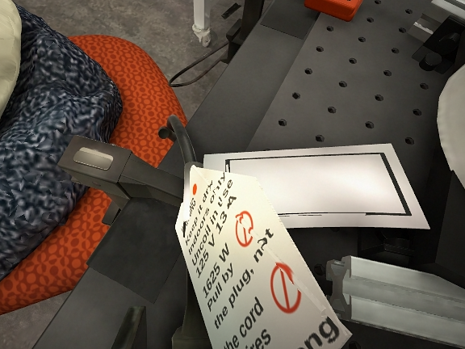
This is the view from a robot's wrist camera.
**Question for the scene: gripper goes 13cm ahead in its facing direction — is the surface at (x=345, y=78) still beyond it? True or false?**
false

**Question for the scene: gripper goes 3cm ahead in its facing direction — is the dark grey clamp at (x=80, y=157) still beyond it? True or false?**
false

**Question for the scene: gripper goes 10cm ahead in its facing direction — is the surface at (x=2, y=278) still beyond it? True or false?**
true

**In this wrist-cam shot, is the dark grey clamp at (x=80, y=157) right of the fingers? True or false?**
false

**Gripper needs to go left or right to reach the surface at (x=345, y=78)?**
right

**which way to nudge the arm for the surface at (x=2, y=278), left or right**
left

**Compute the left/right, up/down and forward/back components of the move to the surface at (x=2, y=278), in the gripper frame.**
left: 27.2cm; down: 11.1cm; forward: 22.6cm

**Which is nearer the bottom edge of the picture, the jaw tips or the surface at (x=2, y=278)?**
the jaw tips

